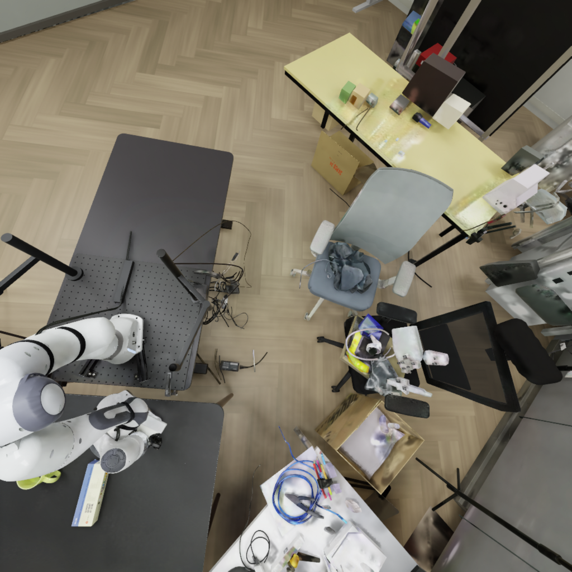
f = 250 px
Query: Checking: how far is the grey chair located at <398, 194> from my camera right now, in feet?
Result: 4.8ft
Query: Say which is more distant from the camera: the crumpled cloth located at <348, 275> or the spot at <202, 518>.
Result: The crumpled cloth located at <348, 275>
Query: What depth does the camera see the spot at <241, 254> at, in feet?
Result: 7.4ft
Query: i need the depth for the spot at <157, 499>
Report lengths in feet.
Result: 3.5ft
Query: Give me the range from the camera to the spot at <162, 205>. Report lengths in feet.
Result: 4.7ft
